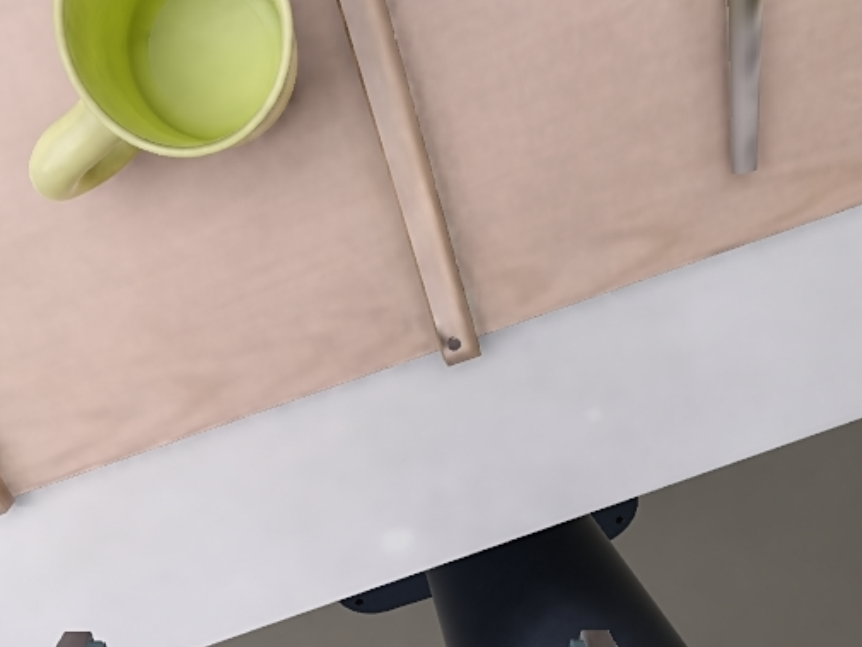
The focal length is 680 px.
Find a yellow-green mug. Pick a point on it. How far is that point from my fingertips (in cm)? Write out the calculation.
Where the fingertips would meet: pixel (339, 631), depth ≈ 13.6 cm
Yellow-green mug: pixel (224, 55), depth ≈ 30.8 cm
Ahead = object depth - fingertip depth = 30.8 - 13.6 = 17.2 cm
Right of the fingertips ≈ -5.7 cm
Down from the fingertips ≈ -20.8 cm
Distance = √(ahead² + right² + down²) = √(17.2² + (-5.7)² + (-20.8)²) = 27.6 cm
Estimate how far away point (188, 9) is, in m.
0.300
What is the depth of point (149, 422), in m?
0.382
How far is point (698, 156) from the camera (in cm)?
34.5
